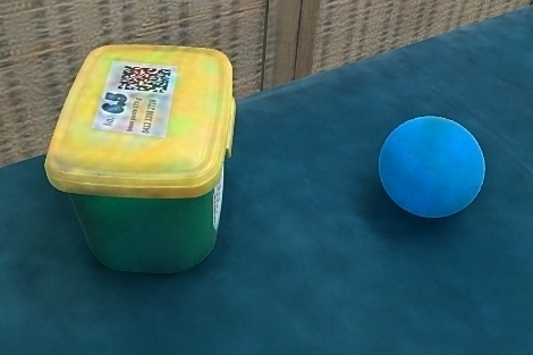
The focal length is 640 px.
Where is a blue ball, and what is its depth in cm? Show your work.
Pixel: (441, 150)
Edges: (378, 167), (485, 167)
Size in the image = 485 - 378 = 107 px
Actual size: about 5.0 cm
Depth = focal length * actual size / size in the image = 640 * 5.0 / 107 = 29.9 cm
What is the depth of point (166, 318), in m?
0.276
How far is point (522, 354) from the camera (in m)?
0.272
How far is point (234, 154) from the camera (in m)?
0.356
